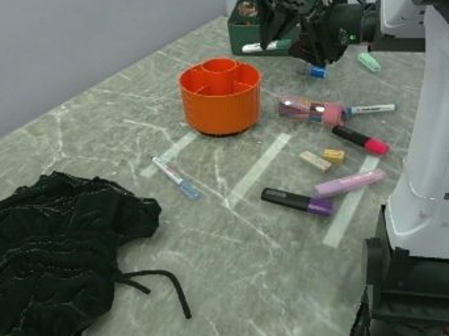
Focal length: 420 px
What's the z-distance of the orange round divided container at 230,84 from the camera?
[A] 0.745 m
[B] 1.495 m
Answer: [A]
camera to the black crumpled cloth at 8,265 distance pls
[A] 1.026 m
[B] 0.467 m
Answer: [B]
how wide the orange round divided container at 230,84 is?
[A] 0.434 m
[B] 0.762 m
[C] 0.141 m
[D] 0.247 m
Answer: [C]
Give the 3D distance separating the black crumpled cloth at 8,265 and the orange round divided container at 230,84.
[A] 0.736 m
[B] 1.232 m
[C] 0.440 m
[D] 2.062 m
Answer: [C]
